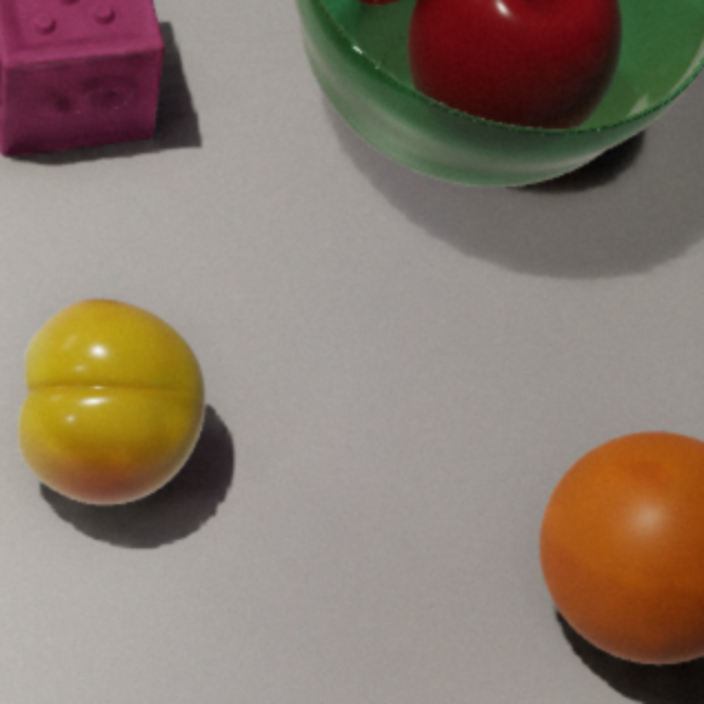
Give me the depth of the orange at [656, 503].
1: 0.567 meters
2: 1.153 meters
1
I'd like the distance from the camera to the pink block at [65, 58].
1: 0.631 meters
2: 0.337 meters
1
What is the distance between the camera and the yellow fruit at [134, 398]?
1: 0.261 meters
2: 0.573 meters
3: 0.119 meters
2
camera to point [356, 203] distance pls
1: 0.686 meters
2: 0.475 meters
3: 0.227 meters
4: 0.328 meters
1
Camera distance of point [658, 614]?
1: 1.231 meters
2: 0.567 meters
2
What depth does the camera see point [243, 352] at?
1: 0.650 meters
2: 3.131 meters
3: 1.427 meters
4: 6.872 meters
1
dist the yellow fruit at [134, 398] to point [658, 614]?
1: 0.168 meters
2: 0.309 meters
1
